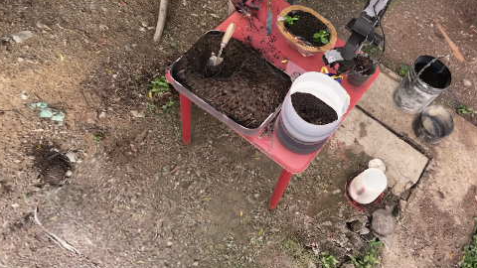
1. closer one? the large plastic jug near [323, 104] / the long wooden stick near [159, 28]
large plastic jug
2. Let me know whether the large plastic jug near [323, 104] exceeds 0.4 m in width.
No.
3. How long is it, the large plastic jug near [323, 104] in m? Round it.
0.4
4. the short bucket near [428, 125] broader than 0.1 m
Yes.
